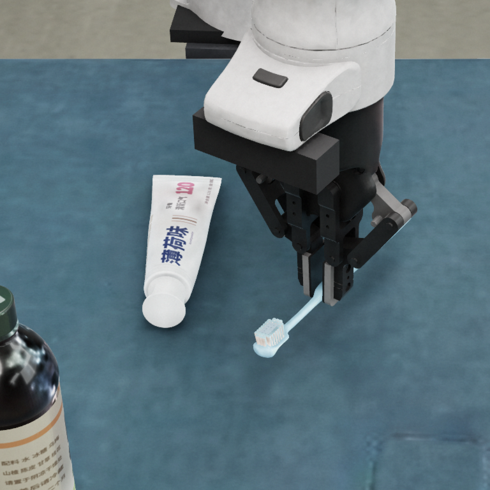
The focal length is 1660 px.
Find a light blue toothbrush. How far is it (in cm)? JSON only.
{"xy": [275, 328], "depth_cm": 109.5}
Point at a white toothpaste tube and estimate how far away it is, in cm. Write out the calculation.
Pixel: (169, 248)
Edge pixels: (148, 236), (206, 240)
Span in the image = sqrt((206 - 148)**2 + (240 - 236)**2) = 58 px
Physical span ~ 4.4 cm
Depth = focal length * physical span / span in the image = 1660 * 4.4 / 58 = 125.9 cm
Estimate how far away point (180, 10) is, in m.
1.545
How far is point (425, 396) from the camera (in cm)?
113.4
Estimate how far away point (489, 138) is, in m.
1.381
